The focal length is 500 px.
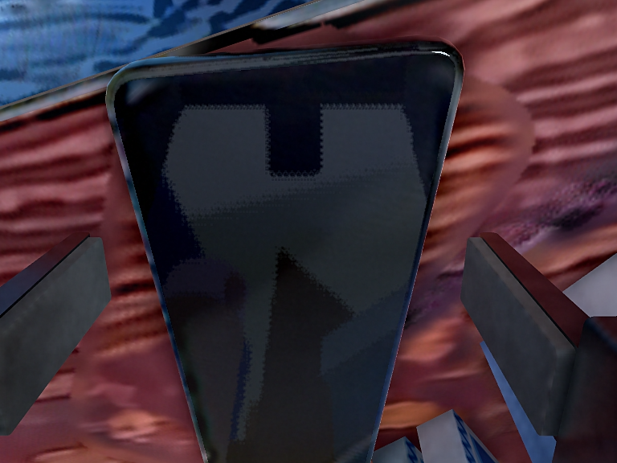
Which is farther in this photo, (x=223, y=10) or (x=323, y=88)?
(x=223, y=10)

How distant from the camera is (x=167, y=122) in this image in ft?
0.387

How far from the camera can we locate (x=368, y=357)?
6.36 inches

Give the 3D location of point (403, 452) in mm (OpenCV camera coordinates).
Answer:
(37, 85, 194)

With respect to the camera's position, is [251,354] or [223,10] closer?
[251,354]

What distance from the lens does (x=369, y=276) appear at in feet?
0.470

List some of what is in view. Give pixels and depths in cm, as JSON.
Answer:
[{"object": "black phone", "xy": [285, 158], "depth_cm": 12.3}]

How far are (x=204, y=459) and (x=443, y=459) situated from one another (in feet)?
0.291

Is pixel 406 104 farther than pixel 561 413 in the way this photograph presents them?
Yes

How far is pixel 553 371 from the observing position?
8.0 cm

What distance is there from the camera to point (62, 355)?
104 millimetres

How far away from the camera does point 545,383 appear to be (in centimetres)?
8.3

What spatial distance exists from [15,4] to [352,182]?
0.249 metres

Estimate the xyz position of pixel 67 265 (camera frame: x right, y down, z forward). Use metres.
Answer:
(-0.051, 0.007, 0.108)

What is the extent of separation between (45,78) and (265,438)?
0.239m

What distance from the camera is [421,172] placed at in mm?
125

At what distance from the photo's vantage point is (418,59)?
0.362 ft

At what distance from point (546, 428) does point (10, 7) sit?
31.7 cm
